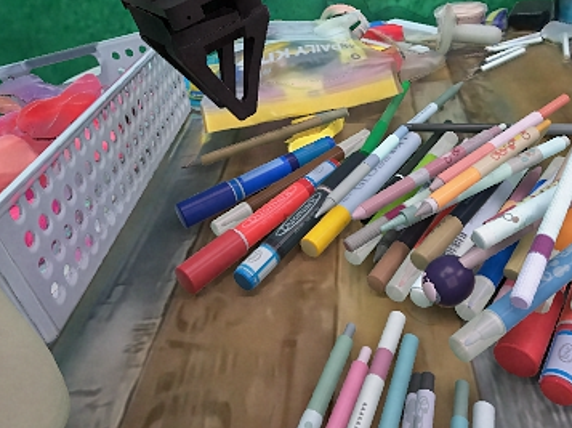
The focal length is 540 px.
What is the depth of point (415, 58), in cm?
56.2
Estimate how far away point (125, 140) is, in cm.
37.9
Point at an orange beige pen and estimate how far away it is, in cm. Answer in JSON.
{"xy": [497, 159], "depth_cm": 32.5}
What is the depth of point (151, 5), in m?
0.312
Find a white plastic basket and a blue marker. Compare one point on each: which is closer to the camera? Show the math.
White plastic basket: pixel (23, 274), depth ≈ 25.4 cm
Blue marker: pixel (196, 212), depth ≈ 38.5 cm
Comparison: 25.4 < 38.5
Answer: white plastic basket
